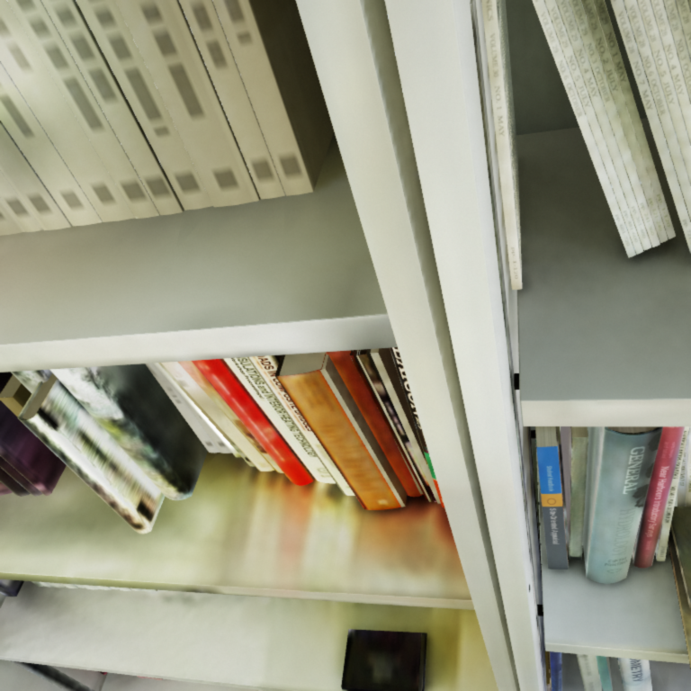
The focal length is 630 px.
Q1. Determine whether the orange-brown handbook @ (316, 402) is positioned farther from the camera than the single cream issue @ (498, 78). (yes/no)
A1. yes

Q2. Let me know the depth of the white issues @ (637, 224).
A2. 0.399 m

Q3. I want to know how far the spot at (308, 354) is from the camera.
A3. 0.552 m

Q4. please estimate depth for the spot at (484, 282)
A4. 0.251 m

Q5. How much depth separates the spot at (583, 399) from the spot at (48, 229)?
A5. 0.134 m

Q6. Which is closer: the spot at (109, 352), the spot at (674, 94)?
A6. the spot at (674, 94)

